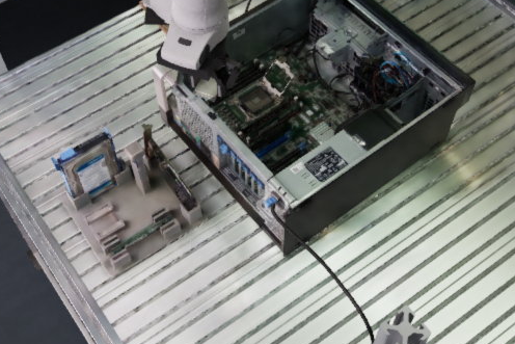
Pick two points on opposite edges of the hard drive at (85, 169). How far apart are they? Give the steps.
True span ~ 11.2 cm
Edges: (64, 182), (116, 152)
Apparent span = sqrt((116 - 64)**2 + (182 - 152)**2) = 60 px
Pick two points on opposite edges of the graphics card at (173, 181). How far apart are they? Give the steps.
True span ~ 17.7 cm
Edges: (144, 131), (190, 209)
Apparent span = sqrt((190 - 144)**2 + (209 - 131)**2) = 91 px
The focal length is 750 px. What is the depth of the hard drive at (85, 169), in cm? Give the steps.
Depth = focal length * true span / apparent span = 750 * 11.2 / 60 = 140.0 cm
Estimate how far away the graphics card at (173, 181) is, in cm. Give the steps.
Depth = focal length * true span / apparent span = 750 * 17.7 / 91 = 145.9 cm
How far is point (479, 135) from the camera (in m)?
1.556
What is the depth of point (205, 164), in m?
1.514
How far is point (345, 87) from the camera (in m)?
1.616
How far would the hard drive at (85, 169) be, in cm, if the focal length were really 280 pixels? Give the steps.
Depth = focal length * true span / apparent span = 280 * 11.2 / 60 = 52.3 cm
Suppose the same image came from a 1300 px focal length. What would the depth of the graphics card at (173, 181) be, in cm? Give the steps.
Depth = focal length * true span / apparent span = 1300 * 17.7 / 91 = 252.9 cm
